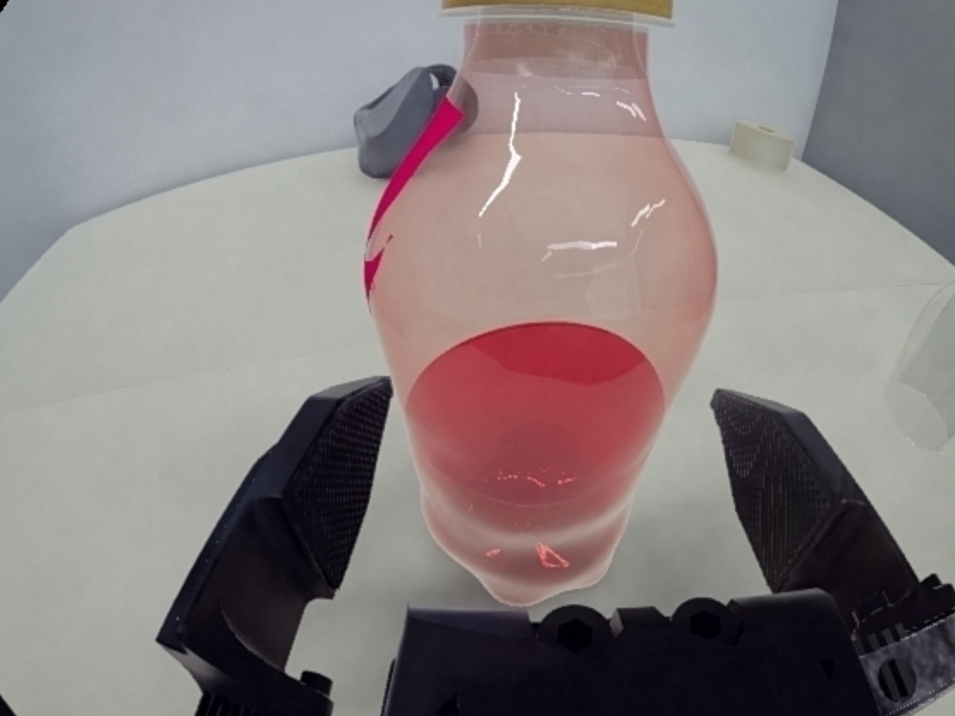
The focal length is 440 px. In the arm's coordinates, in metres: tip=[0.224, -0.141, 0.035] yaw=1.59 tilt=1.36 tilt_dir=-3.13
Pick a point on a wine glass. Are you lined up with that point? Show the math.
Wine glass: pixel (936, 364)
Where the gripper would land if lowered vertically: (542, 501)
Gap right in the picture ≈ 0.189 m
Gap up in the picture ≈ 0.038 m
Picture right, in the arm's axes = (cos(yaw), sin(yaw)) = (cos(1.59), sin(1.59)) = (-0.019, 1.000)
Picture up, in the arm's axes = (-sin(yaw), cos(yaw)) = (-1.000, -0.019)
Move = gap right × picture right + gap up × picture up = 0.189 × (-0.019, 1.000) + 0.038 × (-1.000, -0.019) = (-0.042, 0.188) m
Goal = tip + move = (0.224, -0.141) + (-0.042, 0.188) = (0.182, 0.047) m
Length of the move = √((-0.042)² + 0.188²) = 0.193 m
Lined up (within 0.02 m)? 0.193 ≥ 0.02, so no
